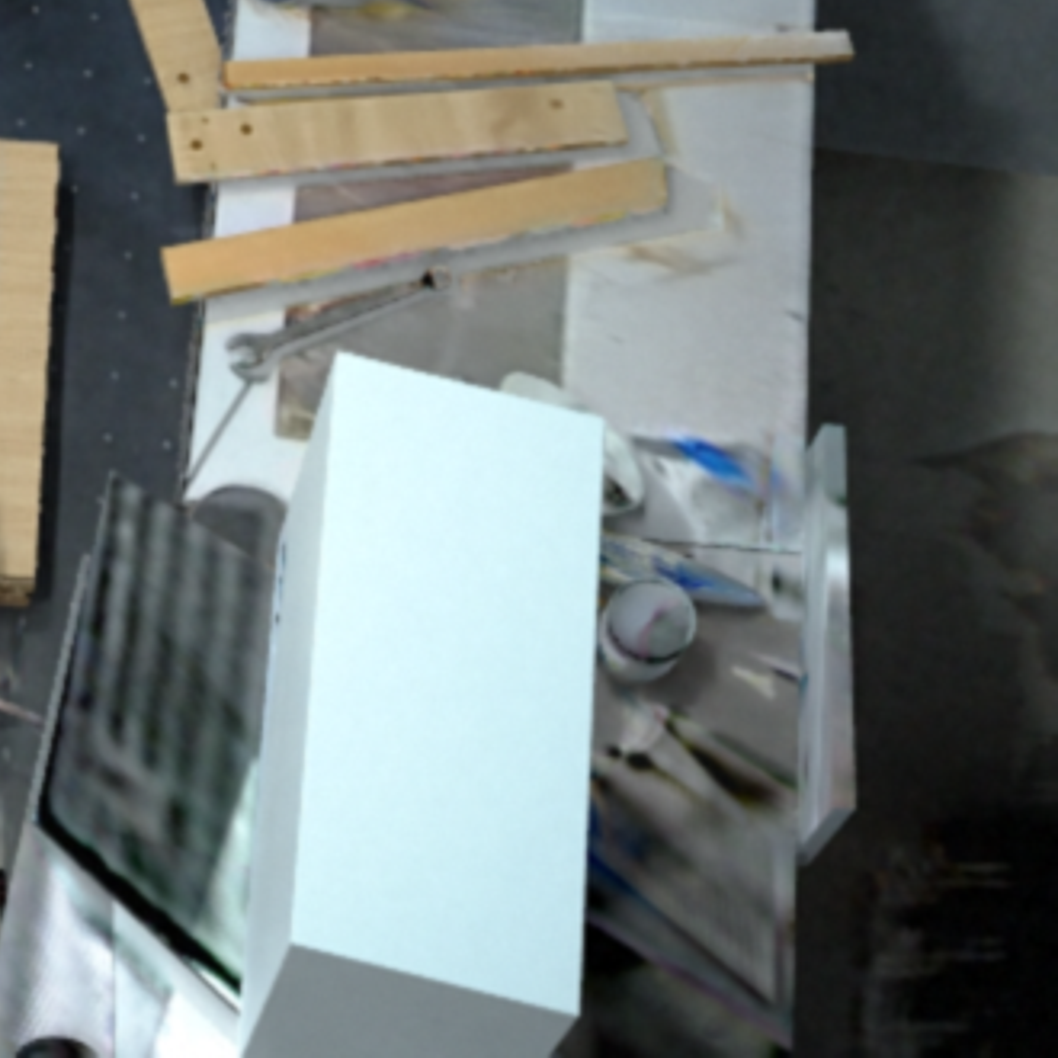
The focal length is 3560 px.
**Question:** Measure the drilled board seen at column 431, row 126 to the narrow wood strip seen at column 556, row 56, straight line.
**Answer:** approximately 0.19 metres

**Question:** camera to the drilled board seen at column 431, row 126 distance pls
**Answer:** approximately 4.35 metres

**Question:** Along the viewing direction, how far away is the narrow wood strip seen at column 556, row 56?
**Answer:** approximately 4.40 metres

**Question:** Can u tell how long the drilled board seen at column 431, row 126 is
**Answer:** approximately 0.56 metres

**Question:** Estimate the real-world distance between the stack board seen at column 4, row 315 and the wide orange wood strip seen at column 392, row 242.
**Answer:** approximately 0.47 metres

